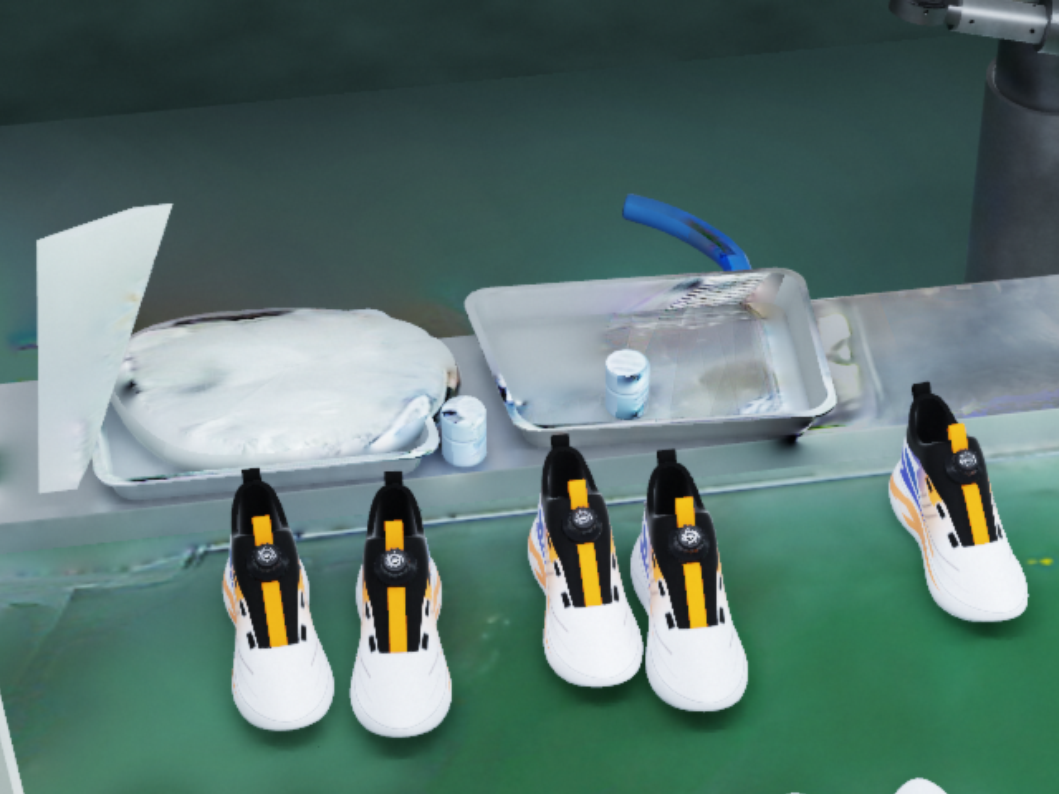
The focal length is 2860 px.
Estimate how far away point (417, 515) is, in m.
2.925
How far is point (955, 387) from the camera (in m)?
3.165
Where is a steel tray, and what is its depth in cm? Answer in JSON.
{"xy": [713, 344], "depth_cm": 322.3}
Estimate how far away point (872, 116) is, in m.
4.834
